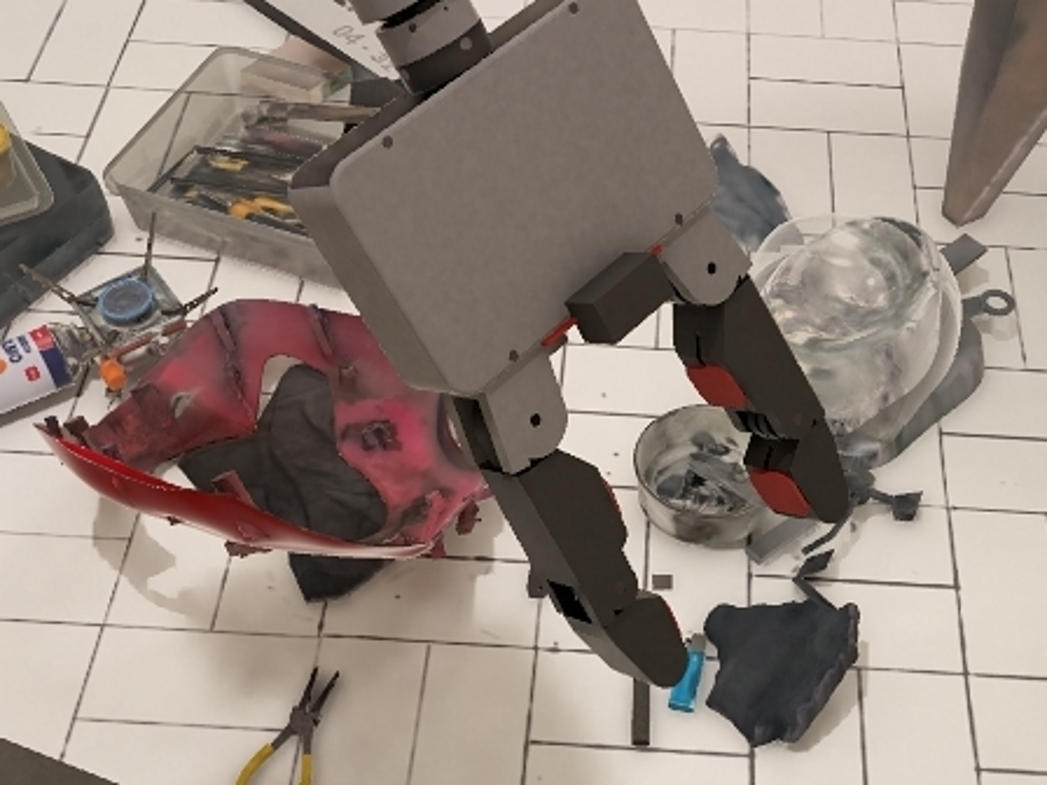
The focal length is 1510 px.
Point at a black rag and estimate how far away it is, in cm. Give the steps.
Location: (779, 690)
Edges: (715, 675), (845, 670)
Size in the image = √((845 − 715)² + (675 − 670)²) = 130 px
True size ≈ 11.7 cm
Distance from the camera = focal length × true size ÷ size in the image = 1510 × 11.7 ÷ 130 = 135.9 cm
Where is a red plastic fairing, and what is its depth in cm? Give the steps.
Location: (375, 428)
Edges: (33, 425), (450, 431)
Size in the image = √((450 − 33)² + (431 − 425)²) = 417 px
True size ≈ 39.2 cm
Distance from the camera = focal length × true size ÷ size in the image = 1510 × 39.2 ÷ 417 = 141.9 cm
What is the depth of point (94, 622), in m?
1.39
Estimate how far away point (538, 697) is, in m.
1.36
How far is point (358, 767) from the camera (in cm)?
130.6
